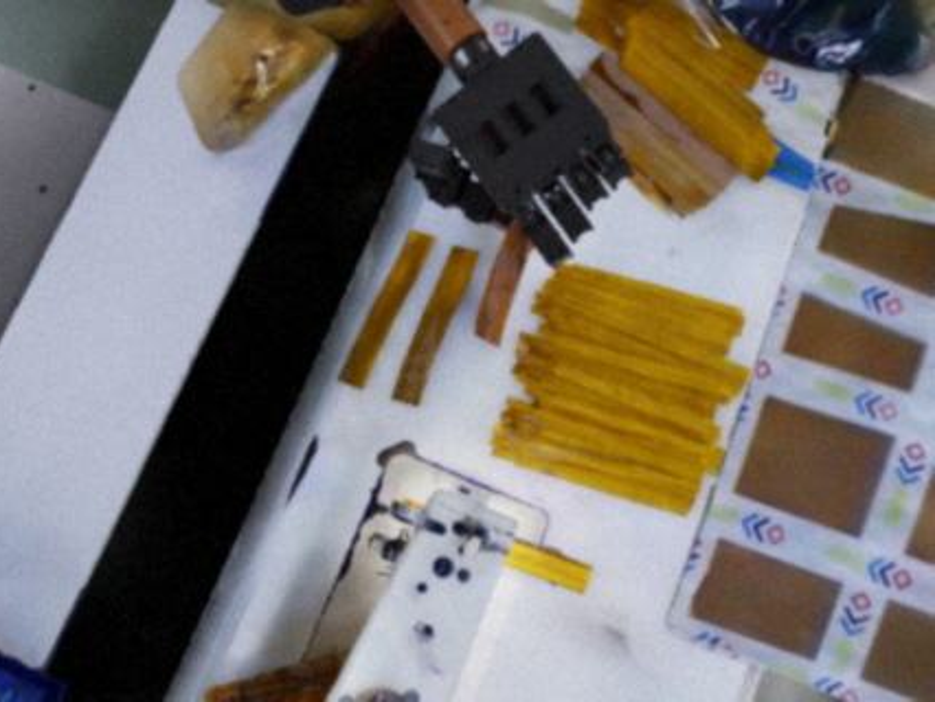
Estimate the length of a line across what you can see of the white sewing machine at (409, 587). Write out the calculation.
Physical span ~ 18.7 cm
Edge pixels: (342, 562), (504, 622)
Apparent span = sqrt((504 - 342)**2 + (622 - 562)**2) = 173 px
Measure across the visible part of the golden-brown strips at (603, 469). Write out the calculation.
Physical span ~ 22.7 cm
Edge pixels: (496, 436), (695, 497)
Apparent span = sqrt((695 - 496)**2 + (497 - 436)**2) = 208 px
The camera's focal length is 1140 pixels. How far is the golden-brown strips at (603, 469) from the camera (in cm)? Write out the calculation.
Depth = focal length * physical span / apparent span = 1140 * 22.7 / 208 = 124.4 cm
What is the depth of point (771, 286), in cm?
130.8
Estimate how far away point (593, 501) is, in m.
1.260
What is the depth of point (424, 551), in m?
1.019
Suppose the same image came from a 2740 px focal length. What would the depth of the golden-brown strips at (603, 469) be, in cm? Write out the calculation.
Depth = focal length * physical span / apparent span = 2740 * 22.7 / 208 = 299.0 cm
